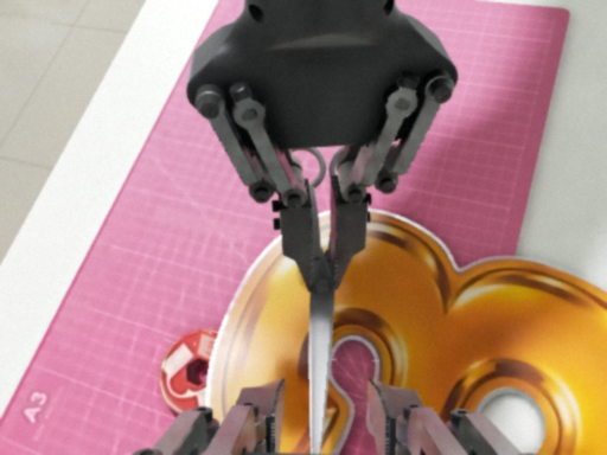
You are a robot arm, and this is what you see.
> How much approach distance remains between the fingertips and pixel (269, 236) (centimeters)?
19.5
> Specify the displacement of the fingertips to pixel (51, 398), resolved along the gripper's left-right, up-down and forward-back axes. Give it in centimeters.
left by 18.7, down by 6.1, forward by 16.6
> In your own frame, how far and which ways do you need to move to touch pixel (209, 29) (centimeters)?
left by 10.1, up by 23.3, forward by 30.6
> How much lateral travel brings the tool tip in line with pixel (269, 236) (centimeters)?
left by 3.8
